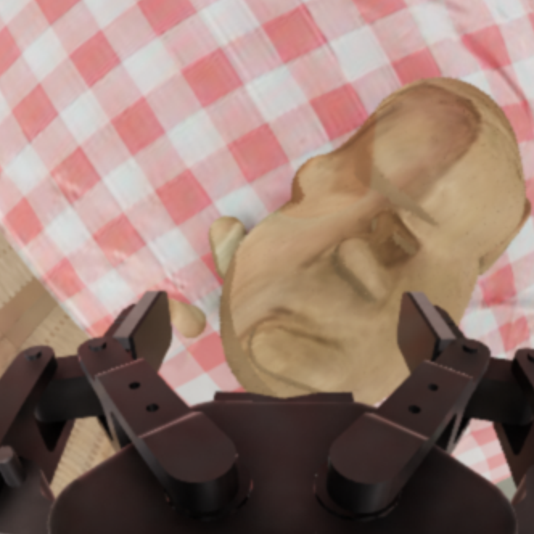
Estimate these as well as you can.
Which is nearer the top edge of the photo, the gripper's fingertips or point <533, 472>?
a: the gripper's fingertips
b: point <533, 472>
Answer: a
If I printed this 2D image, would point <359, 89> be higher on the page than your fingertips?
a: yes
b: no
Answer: a
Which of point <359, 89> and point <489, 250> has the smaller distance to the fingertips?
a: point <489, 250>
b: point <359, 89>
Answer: a
